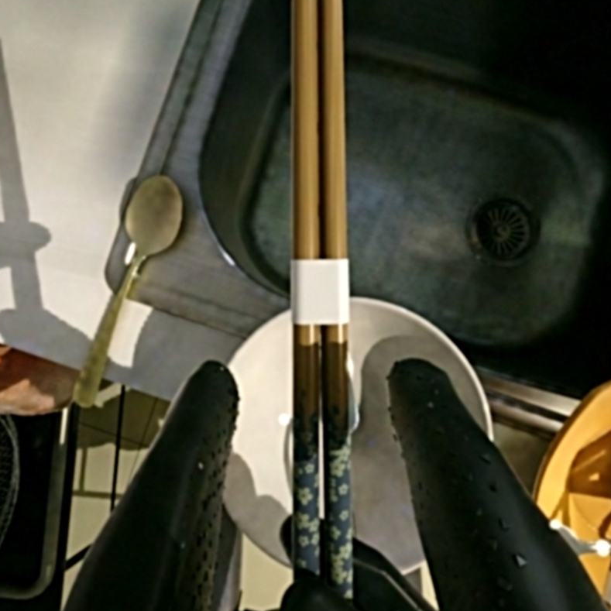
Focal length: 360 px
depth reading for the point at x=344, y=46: 0.446 m
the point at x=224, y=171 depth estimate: 0.357 m
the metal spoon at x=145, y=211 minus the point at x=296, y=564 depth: 0.172 m
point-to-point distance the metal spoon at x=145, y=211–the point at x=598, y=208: 0.547 m
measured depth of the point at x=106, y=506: 1.114 m
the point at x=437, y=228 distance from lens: 0.496 m
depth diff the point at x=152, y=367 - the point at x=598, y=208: -0.186 m
